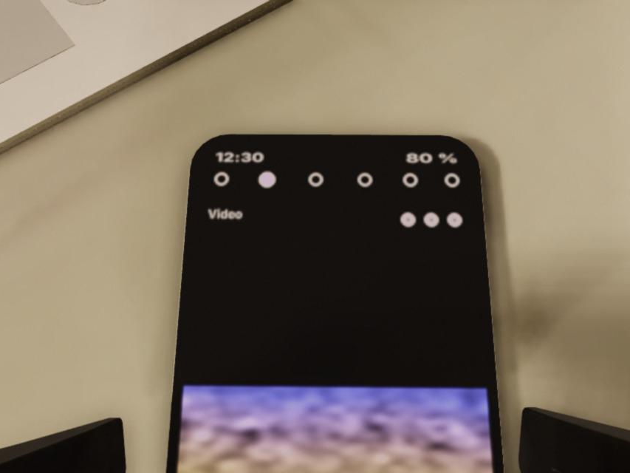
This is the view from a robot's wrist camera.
the point at (x=523, y=462) range from camera ... 120 millimeters
dist the point at (x=371, y=274) to the point at (x=468, y=210) ... 31 millimeters
the point at (x=255, y=140) camera depth ... 150 millimeters
3D dist the point at (x=255, y=140) to the point at (x=168, y=452) ... 81 millimeters
distance from the point at (x=196, y=380) to the point at (x=523, y=462) ... 76 millimeters
the point at (x=196, y=380) z distance from camera ... 132 millimeters
